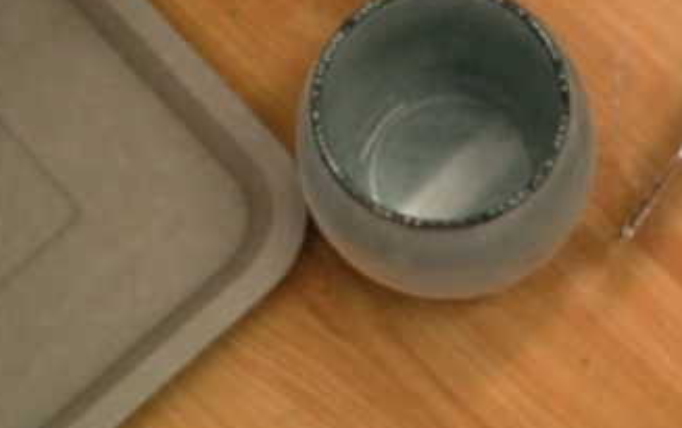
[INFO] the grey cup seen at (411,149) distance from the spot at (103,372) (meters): 0.13
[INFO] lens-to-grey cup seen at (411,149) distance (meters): 0.67
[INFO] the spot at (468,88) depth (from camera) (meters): 0.68
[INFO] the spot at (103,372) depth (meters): 0.67
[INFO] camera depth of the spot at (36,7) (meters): 0.71
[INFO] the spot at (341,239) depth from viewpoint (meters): 0.62
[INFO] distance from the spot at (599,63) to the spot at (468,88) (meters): 0.05
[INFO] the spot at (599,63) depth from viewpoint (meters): 0.69
